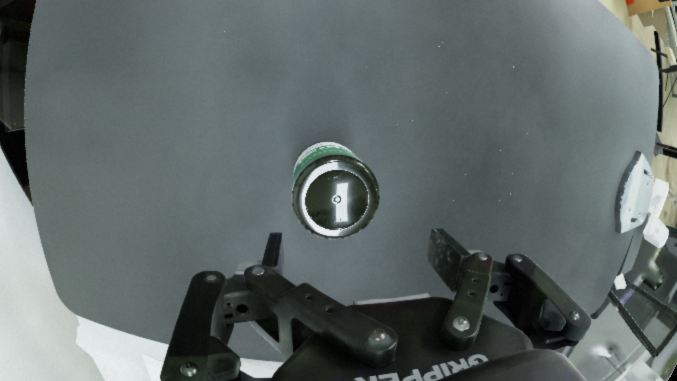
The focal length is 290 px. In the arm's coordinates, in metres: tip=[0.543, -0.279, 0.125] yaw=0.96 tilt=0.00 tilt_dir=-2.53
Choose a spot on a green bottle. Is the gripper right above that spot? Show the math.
Green bottle: pixel (331, 199)
Spot straight below the gripper: (345, 214)
Offset right in the picture ≈ -0.011 m
Offset up in the picture ≈ 0.012 m
Picture right, in the arm's axes = (cos(yaw), sin(yaw)) = (cos(0.96), sin(0.96)) = (0.574, 0.819)
Picture up, in the arm's axes = (-sin(yaw), cos(yaw)) = (-0.819, 0.574)
Move = offset right × picture right + offset up × picture up = -0.011 × (0.574, 0.819) + 0.012 × (-0.819, 0.574) = (-0.016, -0.002) m
Target = tip + move = (0.543, -0.279) + (-0.016, -0.002) = (0.527, -0.281) m
Distance to move = √((-0.016)² + (-0.002)²) = 0.016 m
Lined up (within 0.02 m)? 0.016 < 0.02, so yes
